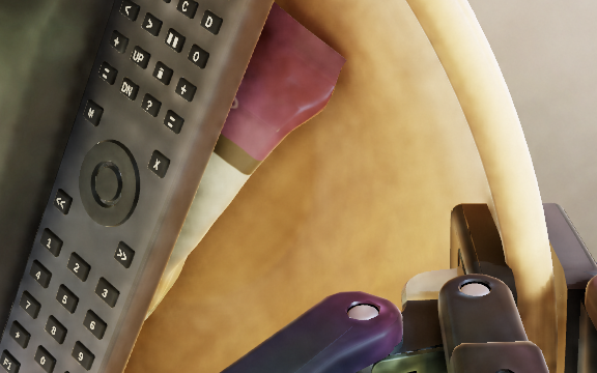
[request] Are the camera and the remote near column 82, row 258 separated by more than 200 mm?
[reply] Yep.
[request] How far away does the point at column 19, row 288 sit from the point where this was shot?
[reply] 267 mm.
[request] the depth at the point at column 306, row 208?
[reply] 276 mm.
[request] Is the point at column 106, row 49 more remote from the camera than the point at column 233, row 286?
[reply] Nope.
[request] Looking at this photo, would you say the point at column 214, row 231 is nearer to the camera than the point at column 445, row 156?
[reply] Nope.
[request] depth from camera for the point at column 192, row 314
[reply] 303 mm.
